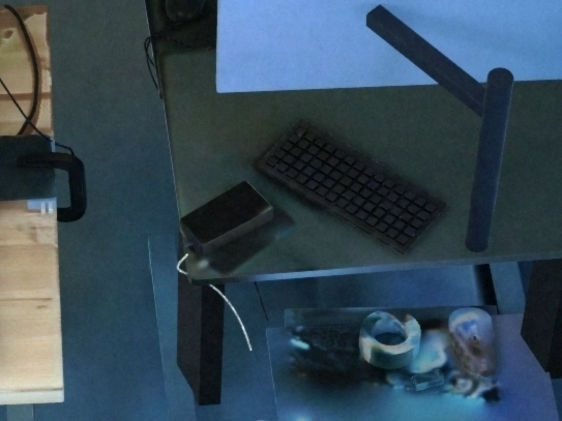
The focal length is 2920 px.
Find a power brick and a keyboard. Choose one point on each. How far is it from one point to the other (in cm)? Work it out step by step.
Power brick: at (231, 207), depth ≈ 448.5 cm
Keyboard: at (378, 211), depth ≈ 449.8 cm
Offset in the image plane ≈ 22.7 cm
Depth offset = 449.8 - 448.5 = 1.3 cm
Distance = sqrt(offset in the image plane^2 + depth offset^2) = sqrt(22.7^2 + 1.3^2) = 22.7 cm
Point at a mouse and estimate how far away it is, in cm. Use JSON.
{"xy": [188, 8], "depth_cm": 483.7}
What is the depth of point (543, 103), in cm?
464.7
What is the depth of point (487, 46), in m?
4.434
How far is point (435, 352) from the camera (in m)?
5.382
